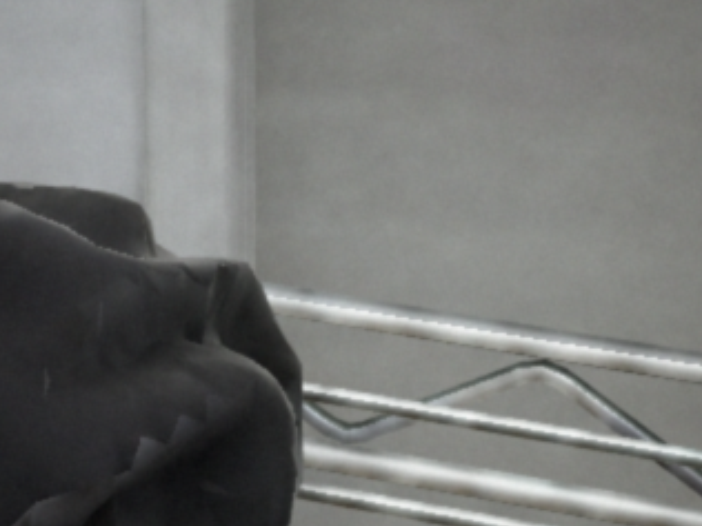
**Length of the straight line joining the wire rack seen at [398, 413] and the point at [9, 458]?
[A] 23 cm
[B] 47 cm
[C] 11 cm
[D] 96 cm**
[C]

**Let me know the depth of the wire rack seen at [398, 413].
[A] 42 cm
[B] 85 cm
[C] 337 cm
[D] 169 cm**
[A]

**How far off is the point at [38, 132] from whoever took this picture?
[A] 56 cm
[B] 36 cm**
[A]

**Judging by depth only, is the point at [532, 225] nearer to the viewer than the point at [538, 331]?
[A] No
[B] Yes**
[A]

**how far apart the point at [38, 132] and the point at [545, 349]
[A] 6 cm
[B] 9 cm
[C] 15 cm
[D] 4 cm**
[C]

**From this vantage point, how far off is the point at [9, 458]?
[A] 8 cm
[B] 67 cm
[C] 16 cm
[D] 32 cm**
[D]

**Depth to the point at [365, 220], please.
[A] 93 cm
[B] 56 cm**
[B]

